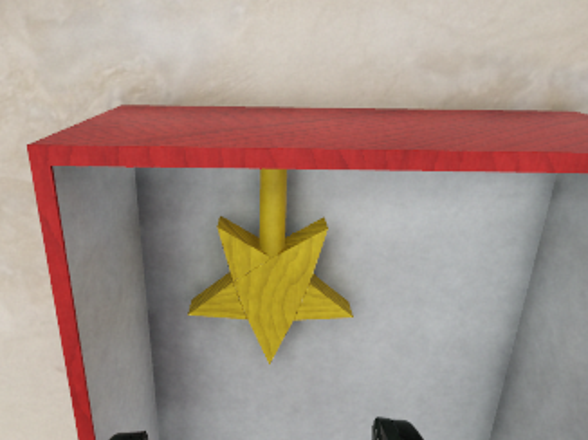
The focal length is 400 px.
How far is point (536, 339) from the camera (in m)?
0.164
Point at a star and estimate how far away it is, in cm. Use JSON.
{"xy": [284, 280], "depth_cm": 15.7}
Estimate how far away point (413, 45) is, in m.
0.146
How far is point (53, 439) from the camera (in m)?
0.208
